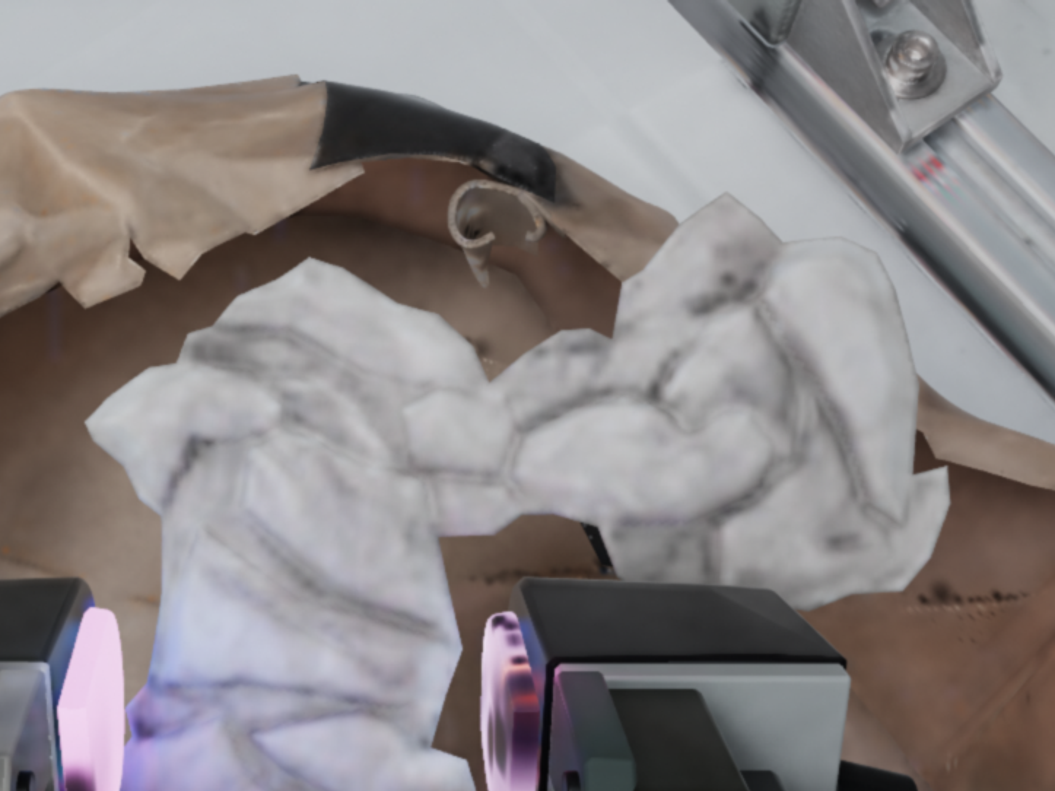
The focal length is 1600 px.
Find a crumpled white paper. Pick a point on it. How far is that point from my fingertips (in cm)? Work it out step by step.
Where the fingertips would meet: pixel (304, 652), depth ≈ 17.1 cm
Crumpled white paper: pixel (311, 628), depth ≈ 16.4 cm
Ahead = object depth − fingertip depth = 16.4 − 17.1 = -0.7 cm
Right of the fingertips ≈ 0.1 cm
Down from the fingertips ≈ -0.3 cm
Total distance = √(ahead² + right² + down²) = √((-0.7)² + 0.1² + (-0.3)²) = 0.8 cm
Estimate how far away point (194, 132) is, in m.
0.267
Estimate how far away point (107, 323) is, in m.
0.336
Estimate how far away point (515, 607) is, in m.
0.160
